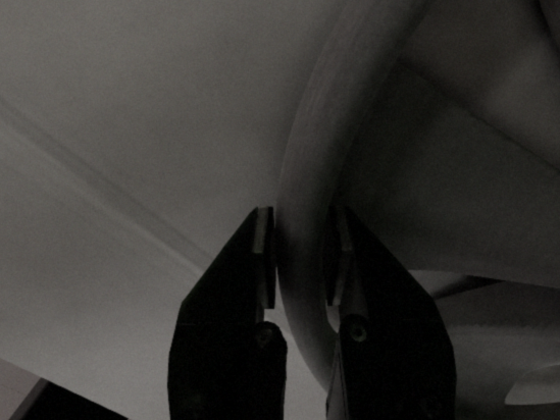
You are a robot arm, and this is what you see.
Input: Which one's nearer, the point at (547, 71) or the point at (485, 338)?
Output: point at (547, 71)
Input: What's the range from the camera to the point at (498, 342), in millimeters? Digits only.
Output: 135
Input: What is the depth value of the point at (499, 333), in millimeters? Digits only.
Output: 130
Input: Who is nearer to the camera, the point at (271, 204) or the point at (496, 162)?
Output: point at (496, 162)
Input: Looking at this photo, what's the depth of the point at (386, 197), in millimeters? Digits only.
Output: 113
